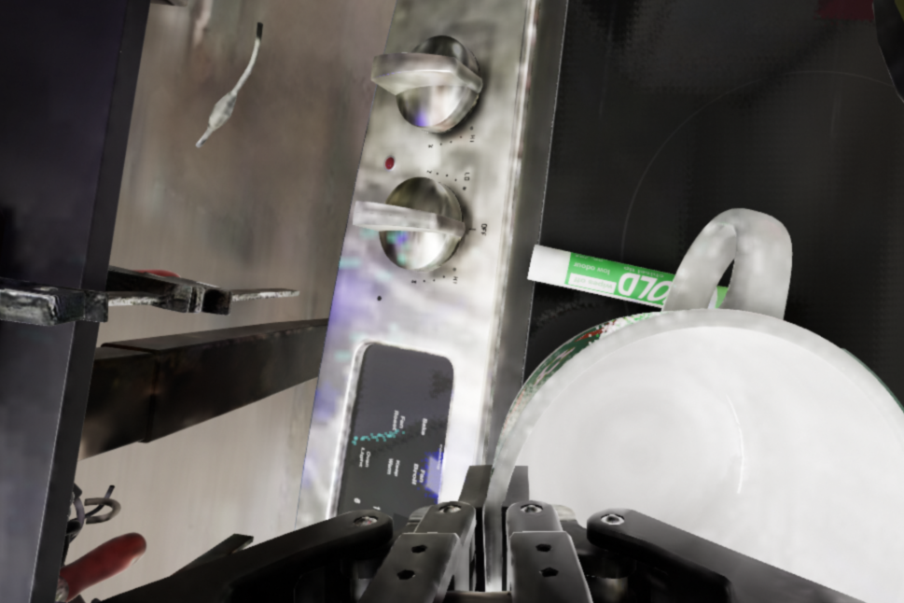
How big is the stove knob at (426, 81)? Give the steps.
Real size ≈ 5.1 cm
Opposite edges: (415, 46), (443, 131)
Apparent size = √((443 − 415)² + (131 − 46)²) = 89 px
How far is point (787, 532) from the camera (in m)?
0.200
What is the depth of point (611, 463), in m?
0.223
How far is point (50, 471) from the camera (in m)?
0.290
